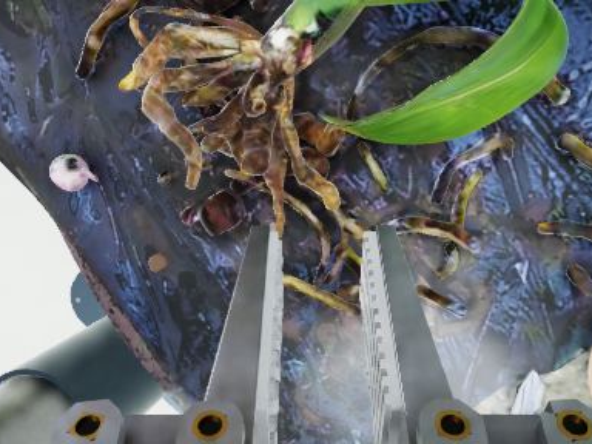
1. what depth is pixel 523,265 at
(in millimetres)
306 mm
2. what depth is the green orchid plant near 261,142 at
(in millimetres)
282 mm
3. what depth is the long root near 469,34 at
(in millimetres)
286 mm
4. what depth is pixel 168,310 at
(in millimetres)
358 mm
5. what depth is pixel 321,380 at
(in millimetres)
341 mm
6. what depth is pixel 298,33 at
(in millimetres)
264 mm
